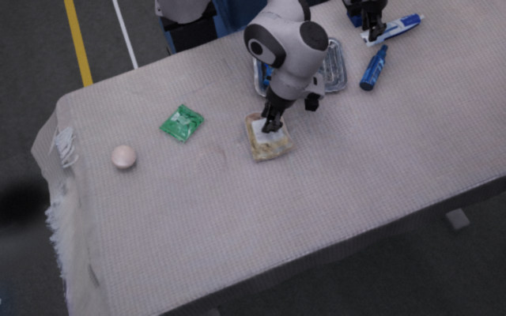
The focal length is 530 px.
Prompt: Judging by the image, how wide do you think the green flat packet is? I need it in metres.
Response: approximately 0.1 m

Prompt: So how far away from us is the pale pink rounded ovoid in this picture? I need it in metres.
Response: approximately 1.4 m

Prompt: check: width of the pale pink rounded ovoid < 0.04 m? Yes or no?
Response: no

